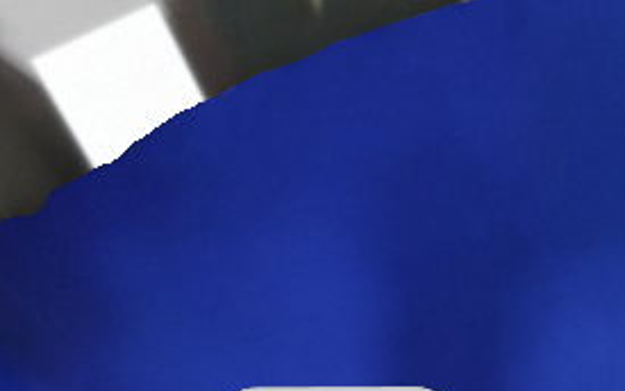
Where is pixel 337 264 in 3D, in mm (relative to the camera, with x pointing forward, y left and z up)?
(322, -15, -40)

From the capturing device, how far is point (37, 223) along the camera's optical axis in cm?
32.5

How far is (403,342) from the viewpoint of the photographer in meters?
0.337

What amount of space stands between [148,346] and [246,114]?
0.157 meters

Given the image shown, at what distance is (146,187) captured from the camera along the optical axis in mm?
312

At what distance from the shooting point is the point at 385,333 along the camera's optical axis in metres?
0.335

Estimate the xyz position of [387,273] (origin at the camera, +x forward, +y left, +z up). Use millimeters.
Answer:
(322, -44, -45)

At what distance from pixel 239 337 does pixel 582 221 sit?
20.9cm

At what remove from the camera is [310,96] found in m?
0.291

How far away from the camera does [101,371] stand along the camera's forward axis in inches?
13.97

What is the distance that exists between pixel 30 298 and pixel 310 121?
0.196 m

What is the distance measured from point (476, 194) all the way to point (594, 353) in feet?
0.433

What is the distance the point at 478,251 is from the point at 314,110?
12.1 centimetres

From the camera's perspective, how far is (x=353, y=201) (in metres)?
0.309

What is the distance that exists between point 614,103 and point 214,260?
229 mm

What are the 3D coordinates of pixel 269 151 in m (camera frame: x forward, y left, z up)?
(0.302, 0.022, 0.023)

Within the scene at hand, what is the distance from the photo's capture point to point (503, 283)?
12.58 inches

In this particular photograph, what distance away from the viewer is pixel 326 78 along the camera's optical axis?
289 mm
